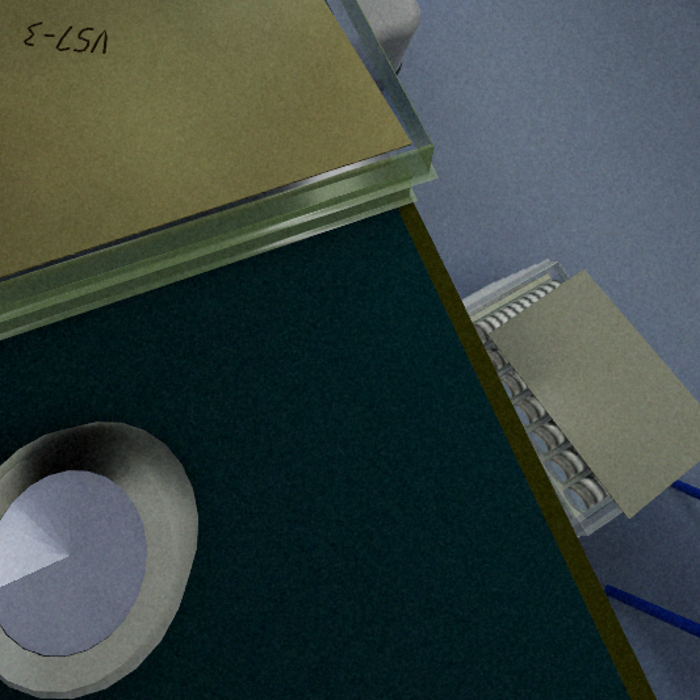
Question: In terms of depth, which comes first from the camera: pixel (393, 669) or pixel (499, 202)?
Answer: Pixel (393, 669)

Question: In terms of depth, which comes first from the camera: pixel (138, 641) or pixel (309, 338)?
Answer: Pixel (138, 641)

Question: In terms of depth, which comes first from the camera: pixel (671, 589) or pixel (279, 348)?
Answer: Pixel (279, 348)

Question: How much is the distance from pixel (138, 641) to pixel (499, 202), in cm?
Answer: 120.9 cm

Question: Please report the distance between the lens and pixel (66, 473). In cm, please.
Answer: 24.7 cm

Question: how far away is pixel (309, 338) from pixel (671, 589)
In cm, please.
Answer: 118.1 cm

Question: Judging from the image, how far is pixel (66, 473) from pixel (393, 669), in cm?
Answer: 22.4 cm

